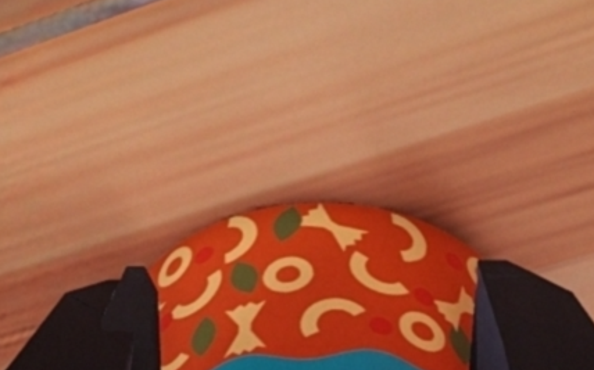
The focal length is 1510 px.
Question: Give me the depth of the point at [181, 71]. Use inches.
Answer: Looks like 7.9 inches.

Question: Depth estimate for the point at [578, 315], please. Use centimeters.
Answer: Somewhere near 16.8 centimeters.

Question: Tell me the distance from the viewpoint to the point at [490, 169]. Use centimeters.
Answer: 21.2 centimeters.

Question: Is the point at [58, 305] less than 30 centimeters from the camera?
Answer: yes

